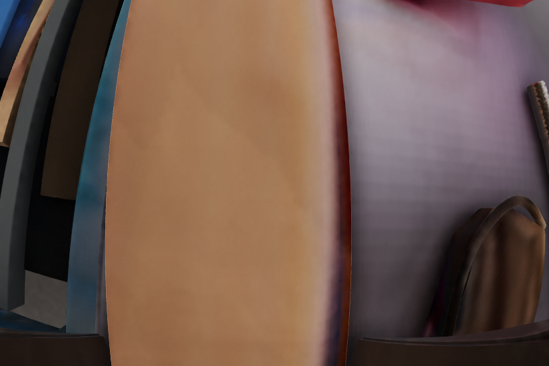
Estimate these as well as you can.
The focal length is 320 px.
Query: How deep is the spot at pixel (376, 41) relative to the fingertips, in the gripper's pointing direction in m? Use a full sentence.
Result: Moving straight along its axis, the tool tip reaches the level of the spot at pixel (376, 41) after 0.048 metres.
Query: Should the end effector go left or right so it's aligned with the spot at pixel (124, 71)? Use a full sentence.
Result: With respect to the fingers, the spot at pixel (124, 71) is located on the left.
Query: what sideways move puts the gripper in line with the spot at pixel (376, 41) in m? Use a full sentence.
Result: The sideways correction needed to align the end effector with the spot at pixel (376, 41) is 0.054 metres right.
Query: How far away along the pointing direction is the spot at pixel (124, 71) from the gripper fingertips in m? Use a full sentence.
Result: The axial distance from the jaws to the spot at pixel (124, 71) is 0.017 metres.
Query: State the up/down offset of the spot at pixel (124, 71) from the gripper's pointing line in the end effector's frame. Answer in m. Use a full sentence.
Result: The TCP, moving up or down in the tool frame to center on the spot at pixel (124, 71), needs to go 0.079 metres up.
